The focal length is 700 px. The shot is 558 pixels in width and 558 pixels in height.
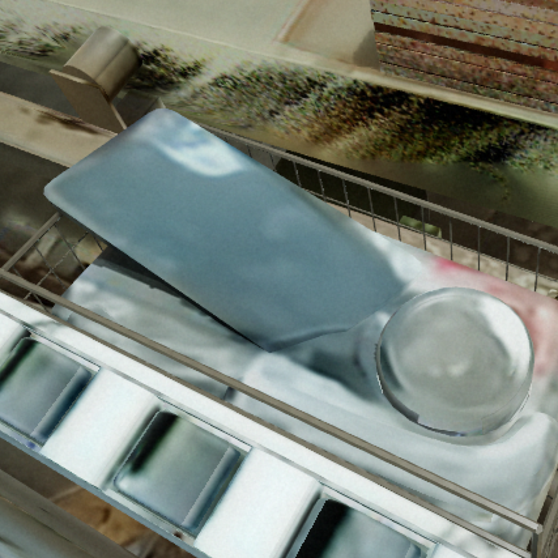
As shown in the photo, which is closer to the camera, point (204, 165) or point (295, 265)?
point (295, 265)

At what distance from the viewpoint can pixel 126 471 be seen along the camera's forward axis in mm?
173

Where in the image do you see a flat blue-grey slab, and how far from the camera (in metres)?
[314,280], 0.313 metres

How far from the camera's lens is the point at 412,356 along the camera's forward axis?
27.0cm

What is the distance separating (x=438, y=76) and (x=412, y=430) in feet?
1.057

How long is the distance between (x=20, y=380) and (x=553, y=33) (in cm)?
36.9

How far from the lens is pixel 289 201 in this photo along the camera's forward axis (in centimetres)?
33.5

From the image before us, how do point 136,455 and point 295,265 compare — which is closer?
point 136,455

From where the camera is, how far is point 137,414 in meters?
0.183

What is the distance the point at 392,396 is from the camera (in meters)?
0.262

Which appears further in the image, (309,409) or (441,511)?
(309,409)

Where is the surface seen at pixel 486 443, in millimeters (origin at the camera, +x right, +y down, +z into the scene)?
(78, 62, 254)

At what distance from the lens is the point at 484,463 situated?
23.1cm

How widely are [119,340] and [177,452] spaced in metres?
0.155

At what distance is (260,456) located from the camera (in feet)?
0.552

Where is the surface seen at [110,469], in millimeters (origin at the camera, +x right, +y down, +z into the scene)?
(-42, 48, 179)

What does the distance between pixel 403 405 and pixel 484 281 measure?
0.082 metres

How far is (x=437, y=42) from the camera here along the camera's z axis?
0.475 metres

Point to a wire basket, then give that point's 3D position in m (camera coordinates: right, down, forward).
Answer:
(553,522), at (0.086, 0.077, 0.209)
